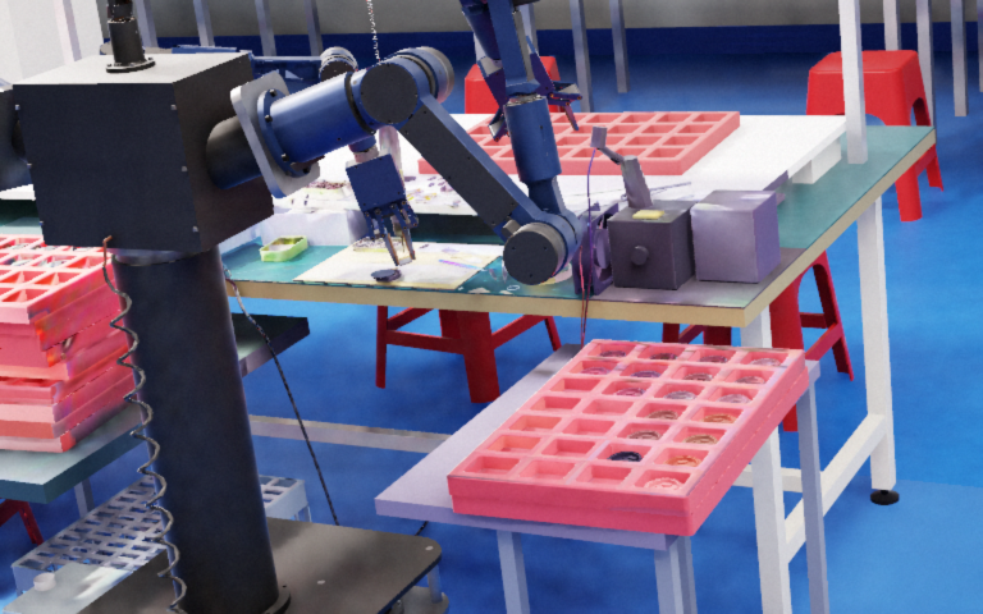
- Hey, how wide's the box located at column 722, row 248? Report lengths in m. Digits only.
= 0.15
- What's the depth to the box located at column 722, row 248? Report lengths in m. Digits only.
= 3.00
